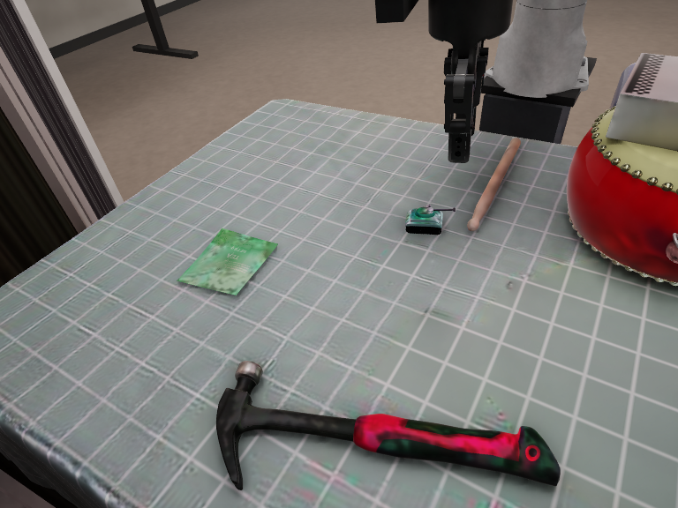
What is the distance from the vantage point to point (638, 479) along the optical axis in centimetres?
33.9

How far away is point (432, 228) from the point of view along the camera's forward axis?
55.7cm

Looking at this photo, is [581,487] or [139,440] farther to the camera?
[139,440]

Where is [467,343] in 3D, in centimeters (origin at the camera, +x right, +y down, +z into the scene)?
(12.6, 8.8, 44.1)

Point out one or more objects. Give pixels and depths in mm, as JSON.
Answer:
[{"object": "green small packet", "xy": [237, 265], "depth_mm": 543}, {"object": "grey box", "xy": [661, 131], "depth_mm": 424}, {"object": "wooden drumstick", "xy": [511, 152], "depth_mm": 664}, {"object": "green toy tank", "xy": [425, 220], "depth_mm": 554}]

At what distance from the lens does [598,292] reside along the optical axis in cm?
47.6

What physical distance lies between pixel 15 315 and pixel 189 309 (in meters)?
0.207

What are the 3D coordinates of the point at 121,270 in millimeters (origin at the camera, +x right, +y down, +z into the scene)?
(-273, 21, 564)

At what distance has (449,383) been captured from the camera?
16.18 inches

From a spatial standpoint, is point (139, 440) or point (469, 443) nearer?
point (469, 443)

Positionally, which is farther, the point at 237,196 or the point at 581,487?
the point at 237,196

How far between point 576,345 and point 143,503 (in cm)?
40.5

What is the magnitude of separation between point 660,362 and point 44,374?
1.948ft

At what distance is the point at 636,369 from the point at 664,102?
24.4 centimetres

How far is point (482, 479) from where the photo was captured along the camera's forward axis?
1.143 ft

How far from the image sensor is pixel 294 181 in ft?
2.241

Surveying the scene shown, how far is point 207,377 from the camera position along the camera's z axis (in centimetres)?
43.8

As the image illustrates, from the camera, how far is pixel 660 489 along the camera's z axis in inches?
13.10
